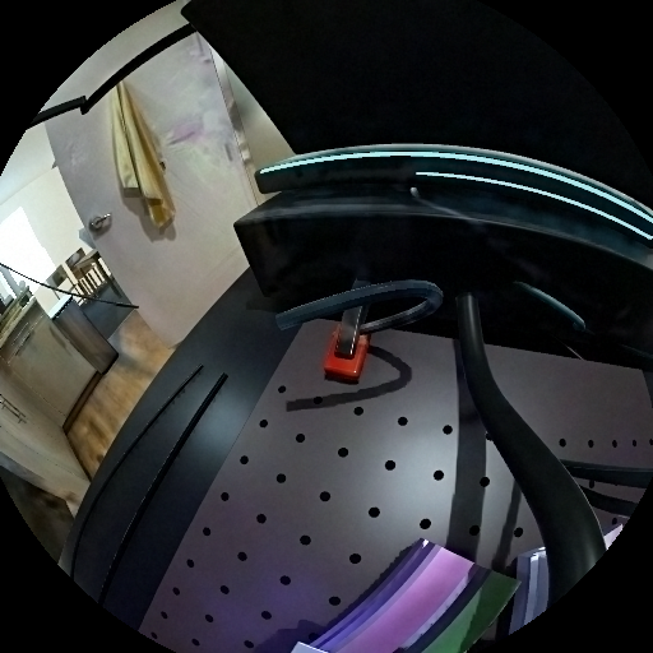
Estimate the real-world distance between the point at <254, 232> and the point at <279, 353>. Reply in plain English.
It's about 10.0 cm.
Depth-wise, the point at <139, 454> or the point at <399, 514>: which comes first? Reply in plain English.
The point at <399, 514> is closest.
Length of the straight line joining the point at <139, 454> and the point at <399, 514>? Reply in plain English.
approx 19.7 cm
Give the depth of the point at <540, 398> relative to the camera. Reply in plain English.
Depth: 10.6 cm.
